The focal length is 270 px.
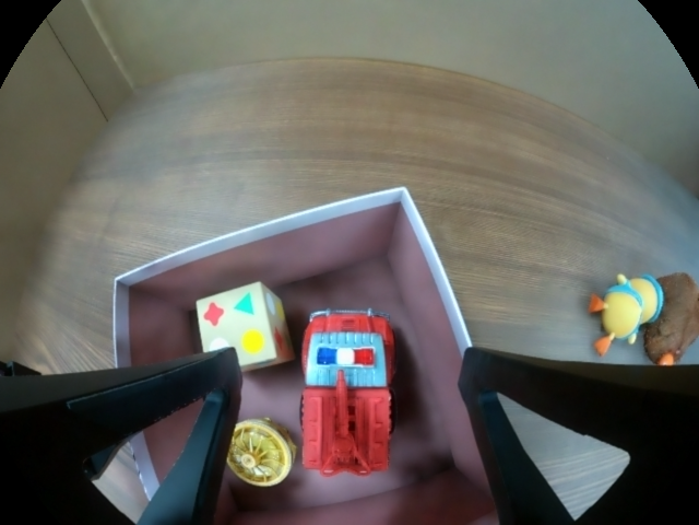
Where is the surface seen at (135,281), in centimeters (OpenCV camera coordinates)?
(-13.9, 1.2, 13.6)

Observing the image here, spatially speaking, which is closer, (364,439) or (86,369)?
(364,439)

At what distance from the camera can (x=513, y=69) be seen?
0.972ft

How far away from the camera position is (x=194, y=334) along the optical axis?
0.201 metres

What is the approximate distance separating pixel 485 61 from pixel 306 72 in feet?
0.935

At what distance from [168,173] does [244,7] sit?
0.300 meters

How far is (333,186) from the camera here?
25.2cm

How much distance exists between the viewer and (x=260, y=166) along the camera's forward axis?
0.873ft

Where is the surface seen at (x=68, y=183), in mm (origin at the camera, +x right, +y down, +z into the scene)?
(-554, -156, 303)

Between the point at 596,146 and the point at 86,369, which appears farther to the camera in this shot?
the point at 596,146

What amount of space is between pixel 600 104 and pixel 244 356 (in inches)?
24.65

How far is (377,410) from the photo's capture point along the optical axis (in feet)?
0.391

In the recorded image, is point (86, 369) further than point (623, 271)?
No

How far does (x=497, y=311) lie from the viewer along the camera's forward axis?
20.3cm

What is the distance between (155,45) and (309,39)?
326 mm

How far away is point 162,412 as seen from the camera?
36mm

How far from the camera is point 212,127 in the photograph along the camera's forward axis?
30.1 cm
